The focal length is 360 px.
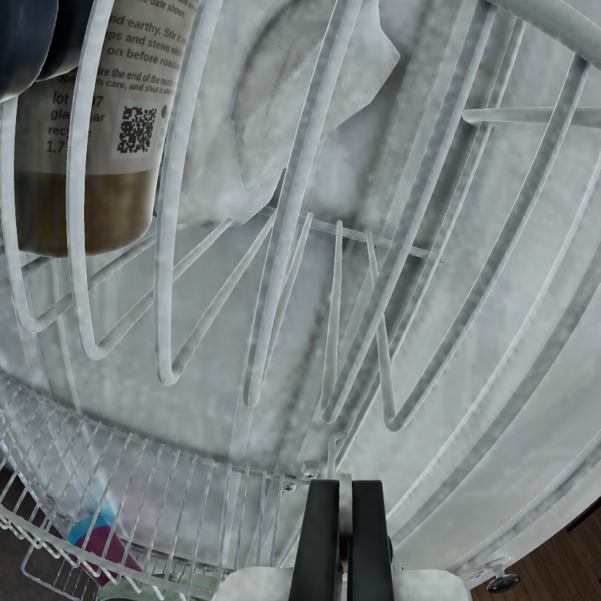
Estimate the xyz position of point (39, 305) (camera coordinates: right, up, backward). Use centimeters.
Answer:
(-18.4, -1.0, -20.6)

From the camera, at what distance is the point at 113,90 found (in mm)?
51

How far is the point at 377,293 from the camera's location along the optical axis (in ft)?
0.134

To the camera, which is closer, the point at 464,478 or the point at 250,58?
the point at 250,58

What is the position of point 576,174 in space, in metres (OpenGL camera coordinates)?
(0.138, 0.061, -0.132)

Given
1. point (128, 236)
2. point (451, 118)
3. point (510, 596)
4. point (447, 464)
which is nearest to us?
point (451, 118)

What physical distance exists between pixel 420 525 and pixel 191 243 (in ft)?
1.131

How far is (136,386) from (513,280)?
241 mm

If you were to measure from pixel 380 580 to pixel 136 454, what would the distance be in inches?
11.19

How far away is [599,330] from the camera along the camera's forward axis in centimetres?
18.2

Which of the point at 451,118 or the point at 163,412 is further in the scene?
the point at 163,412

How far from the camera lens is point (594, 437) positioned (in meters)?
0.243

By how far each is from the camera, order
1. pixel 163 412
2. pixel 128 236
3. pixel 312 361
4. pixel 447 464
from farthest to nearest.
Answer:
pixel 447 464, pixel 163 412, pixel 312 361, pixel 128 236

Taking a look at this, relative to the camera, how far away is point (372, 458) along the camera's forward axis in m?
0.241

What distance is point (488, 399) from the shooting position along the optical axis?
0.220 meters

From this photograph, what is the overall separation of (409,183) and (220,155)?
0.277 feet

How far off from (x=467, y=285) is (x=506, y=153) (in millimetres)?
70

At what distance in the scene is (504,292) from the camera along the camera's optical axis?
16.8 centimetres

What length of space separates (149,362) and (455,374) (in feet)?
0.614

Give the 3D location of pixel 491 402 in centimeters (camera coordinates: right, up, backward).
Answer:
(13.1, -7.6, -22.1)

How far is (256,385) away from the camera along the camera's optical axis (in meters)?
0.050

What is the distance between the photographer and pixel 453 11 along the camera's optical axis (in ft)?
0.345

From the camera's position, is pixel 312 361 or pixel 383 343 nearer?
pixel 383 343
